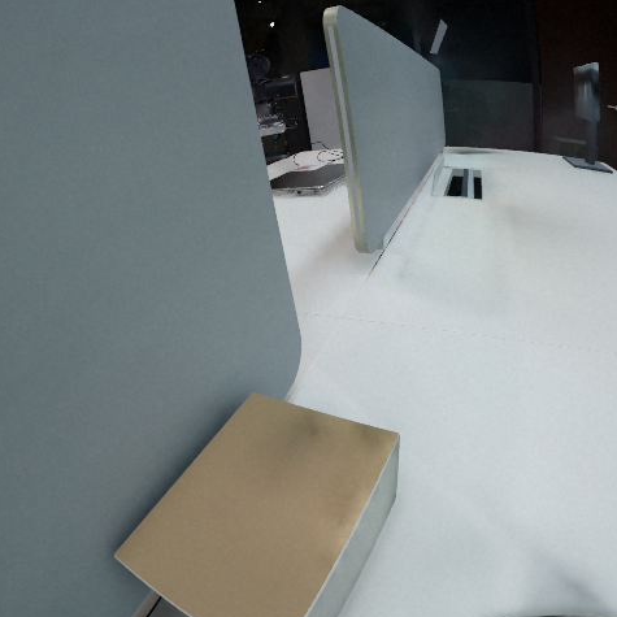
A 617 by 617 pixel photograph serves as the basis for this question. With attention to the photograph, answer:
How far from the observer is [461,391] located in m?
0.28

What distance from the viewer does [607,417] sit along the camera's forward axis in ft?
0.73

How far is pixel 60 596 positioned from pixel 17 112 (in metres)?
0.20

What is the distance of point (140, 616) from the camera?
0.15m

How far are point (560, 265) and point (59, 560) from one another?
59.4 centimetres

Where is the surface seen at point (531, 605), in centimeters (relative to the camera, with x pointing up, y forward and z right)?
(-16.0, 12.9, 12.4)

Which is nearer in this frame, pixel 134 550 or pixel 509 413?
pixel 134 550

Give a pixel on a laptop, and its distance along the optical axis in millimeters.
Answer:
[324, 183], 896 millimeters

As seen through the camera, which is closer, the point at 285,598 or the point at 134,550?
the point at 285,598

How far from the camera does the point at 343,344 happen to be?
0.36 m

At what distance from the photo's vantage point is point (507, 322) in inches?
13.79

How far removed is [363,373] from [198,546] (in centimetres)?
21.6

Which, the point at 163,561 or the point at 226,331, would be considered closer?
the point at 163,561

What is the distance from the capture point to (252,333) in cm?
23.5

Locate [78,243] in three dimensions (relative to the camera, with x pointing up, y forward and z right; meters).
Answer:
(0.026, 0.121, -0.087)

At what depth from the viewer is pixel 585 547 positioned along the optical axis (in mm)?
147

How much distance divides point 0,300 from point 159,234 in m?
0.08

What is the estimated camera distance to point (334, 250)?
1.868ft
